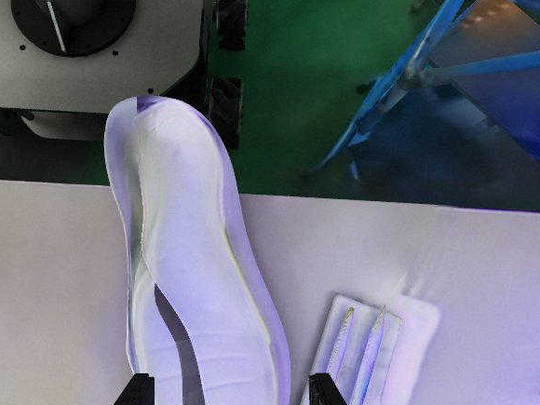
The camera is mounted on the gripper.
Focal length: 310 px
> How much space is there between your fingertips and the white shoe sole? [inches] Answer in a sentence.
The distance from the fingertips to the white shoe sole is 3.5 in.
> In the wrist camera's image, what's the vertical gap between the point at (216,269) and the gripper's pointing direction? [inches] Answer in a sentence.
Seen from the wrist camera, the point at (216,269) sits off the gripper axis vertically, at 2.0 in up.
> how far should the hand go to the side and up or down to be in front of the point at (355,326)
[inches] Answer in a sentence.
To face the point at (355,326) head-on, the hand should translate 3.5 in right and 0.1 in up.
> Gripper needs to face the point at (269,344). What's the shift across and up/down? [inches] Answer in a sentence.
For a straight-on approach to the point at (269,344), shift the end effector 0.9 in right and 0.1 in up.
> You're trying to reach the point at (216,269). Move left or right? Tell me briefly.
Measured against the claw, the point at (216,269) lies left.
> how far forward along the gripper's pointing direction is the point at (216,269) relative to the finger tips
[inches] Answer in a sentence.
Looking down the gripper's axis, the fingertips are behind the point at (216,269) by 2.2 in.
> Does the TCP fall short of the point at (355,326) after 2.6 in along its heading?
Yep.
